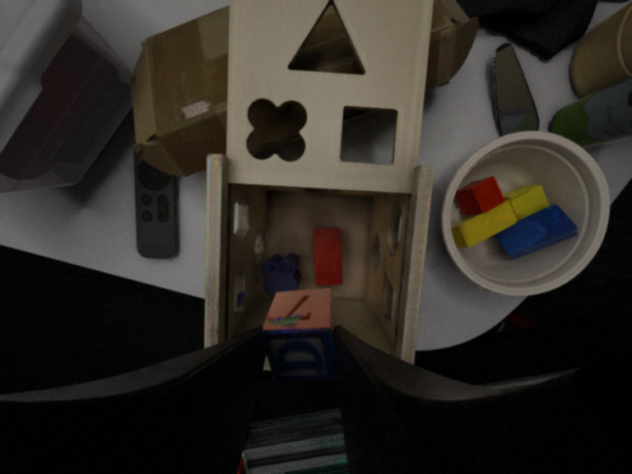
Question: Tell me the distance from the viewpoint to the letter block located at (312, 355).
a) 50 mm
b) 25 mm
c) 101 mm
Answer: c) 101 mm

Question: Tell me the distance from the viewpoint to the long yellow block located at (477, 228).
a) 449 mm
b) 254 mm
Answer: b) 254 mm

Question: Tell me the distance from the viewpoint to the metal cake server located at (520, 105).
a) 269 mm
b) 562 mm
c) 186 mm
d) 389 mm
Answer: a) 269 mm

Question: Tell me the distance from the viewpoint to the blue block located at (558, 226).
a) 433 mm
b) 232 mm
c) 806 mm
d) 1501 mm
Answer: b) 232 mm

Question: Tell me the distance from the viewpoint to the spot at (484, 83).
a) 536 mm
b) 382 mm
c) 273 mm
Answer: c) 273 mm

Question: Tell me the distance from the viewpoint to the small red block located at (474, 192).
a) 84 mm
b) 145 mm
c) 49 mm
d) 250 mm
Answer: d) 250 mm

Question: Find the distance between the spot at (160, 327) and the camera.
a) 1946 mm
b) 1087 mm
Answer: b) 1087 mm

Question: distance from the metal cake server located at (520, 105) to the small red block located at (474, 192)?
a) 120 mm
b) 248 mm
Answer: a) 120 mm

